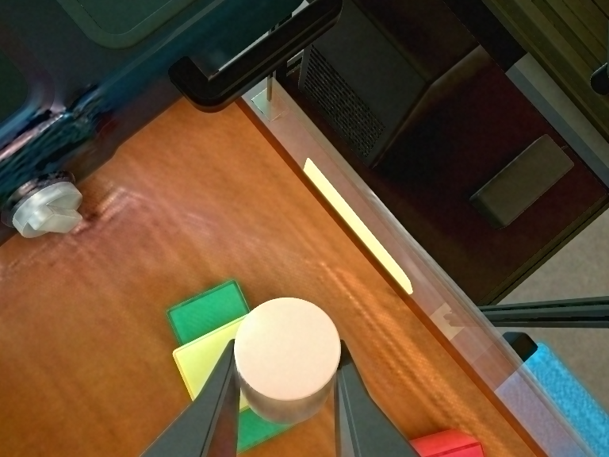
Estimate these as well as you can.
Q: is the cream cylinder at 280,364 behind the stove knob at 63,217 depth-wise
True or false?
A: false
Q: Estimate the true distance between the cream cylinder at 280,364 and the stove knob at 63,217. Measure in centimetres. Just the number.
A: 13.5
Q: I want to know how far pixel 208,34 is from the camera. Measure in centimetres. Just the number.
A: 24.3
